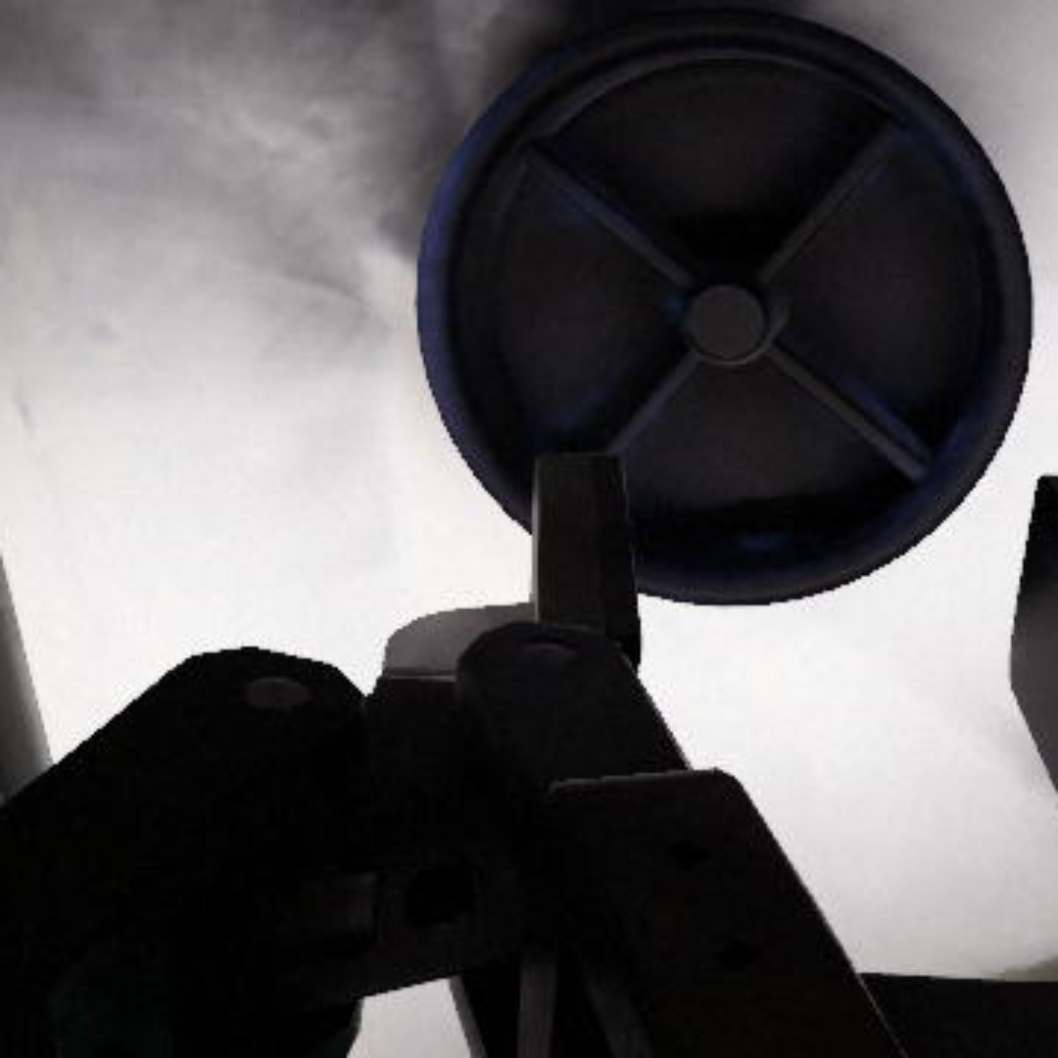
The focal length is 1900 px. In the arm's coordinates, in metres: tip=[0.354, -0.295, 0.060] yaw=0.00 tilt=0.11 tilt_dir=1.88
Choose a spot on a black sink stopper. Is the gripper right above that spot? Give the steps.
Black sink stopper: at (777, 201)
Going straight down, the gripper lands at: (729, 365)
Gap right in the picture ≈ 0.006 m
Gap up in the picture ≈ 0.020 m
Picture right, in the arm's axes = (cos(yaw), sin(yaw)) = (cos(0.00), sin(0.00)) = (1.000, 0.000)
Picture up, in the arm's axes = (-sin(yaw), cos(yaw)) = (0.000, 1.000)
Move = gap right × picture right + gap up × picture up = 0.006 × (1.000, 0.000) + 0.020 × (0.000, 1.000) = (0.006, 0.020) m
Goal = tip + move = (0.354, -0.295) + (0.006, 0.020) = (0.360, -0.275) m
Length of the move = √(0.006² + 0.020²) = 0.021 m
Lined up (within 0.02 m)? 0.021 ≥ 0.02, so no
